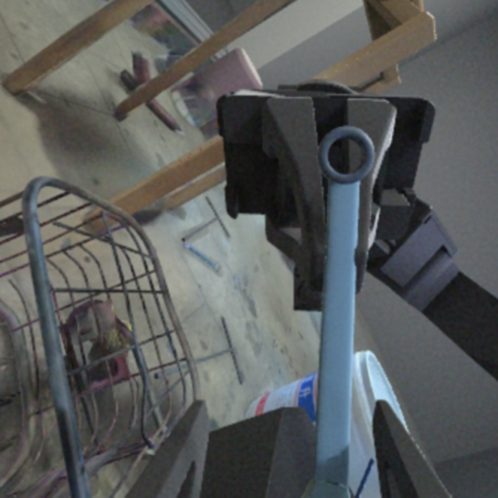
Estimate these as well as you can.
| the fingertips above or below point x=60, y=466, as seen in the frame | above |
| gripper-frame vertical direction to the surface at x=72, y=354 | down |
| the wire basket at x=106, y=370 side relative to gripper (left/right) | left |
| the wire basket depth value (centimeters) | 38 |
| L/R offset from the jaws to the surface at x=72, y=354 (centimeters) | left 28 |
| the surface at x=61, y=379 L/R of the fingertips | left |
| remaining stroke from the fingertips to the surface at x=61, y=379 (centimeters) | 6 |
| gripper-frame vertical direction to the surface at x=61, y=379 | down |
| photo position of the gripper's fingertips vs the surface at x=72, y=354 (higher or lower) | lower |
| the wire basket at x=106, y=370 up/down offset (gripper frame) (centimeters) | down 23 |
